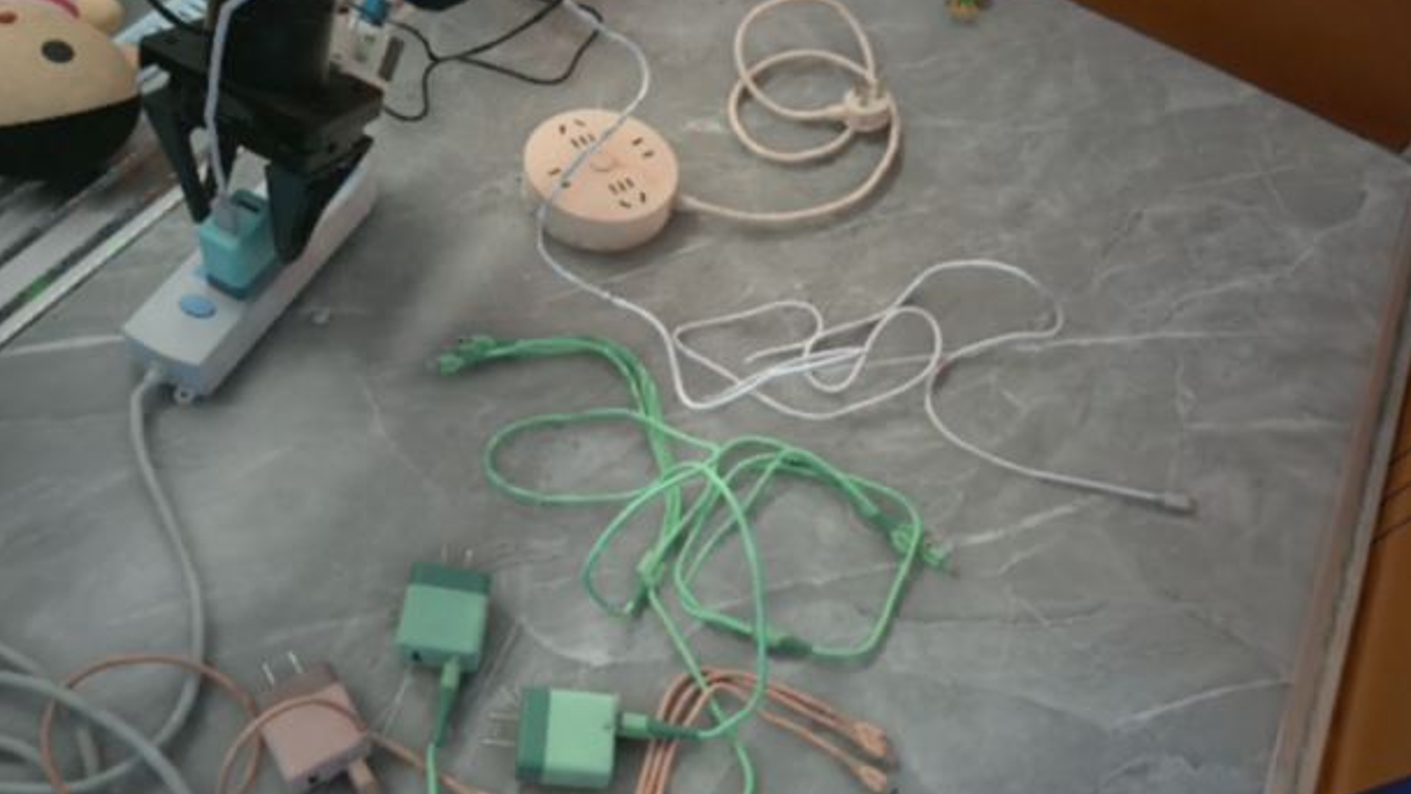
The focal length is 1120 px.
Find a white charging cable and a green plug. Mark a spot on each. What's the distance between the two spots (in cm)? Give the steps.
White charging cable: pixel (1168, 502), depth ≈ 67.5 cm
Green plug: pixel (442, 595), depth ≈ 55.3 cm
Difference across the image ≈ 41.8 cm
Depth difference = 67.5 - 55.3 = 12.2 cm
Total distance = sqrt(difference across the image^2 + depth difference^2) = sqrt(41.8^2 + 12.2^2) = 43.5 cm
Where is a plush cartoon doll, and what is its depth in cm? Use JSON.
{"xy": [22, 91], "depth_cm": 62.0}
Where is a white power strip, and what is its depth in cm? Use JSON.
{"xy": [172, 342], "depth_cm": 60.2}
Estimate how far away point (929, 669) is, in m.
0.601
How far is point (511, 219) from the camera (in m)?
0.726
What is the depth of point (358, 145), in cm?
58.4
